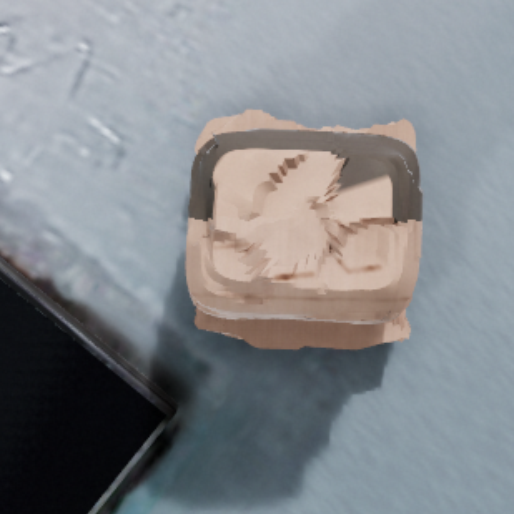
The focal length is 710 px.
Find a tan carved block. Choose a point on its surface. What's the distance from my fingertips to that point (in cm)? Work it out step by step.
Where the fingertips would meet: pixel (285, 469), depth ≈ 10.7 cm
Tan carved block: pixel (321, 255), depth ≈ 15.7 cm
Ahead = object depth - fingertip depth = 15.7 - 10.7 = 5.0 cm
Right of the fingertips ≈ 0.6 cm
Down from the fingertips ≈ -2.8 cm
Distance = sqrt(ahead^2 + right^2 + down^2) = sqrt(5.0^2 + 0.6^2 + (-2.8)^2) = 5.8 cm
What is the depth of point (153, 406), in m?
0.226
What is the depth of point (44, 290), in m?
0.238
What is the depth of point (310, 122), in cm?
24.5
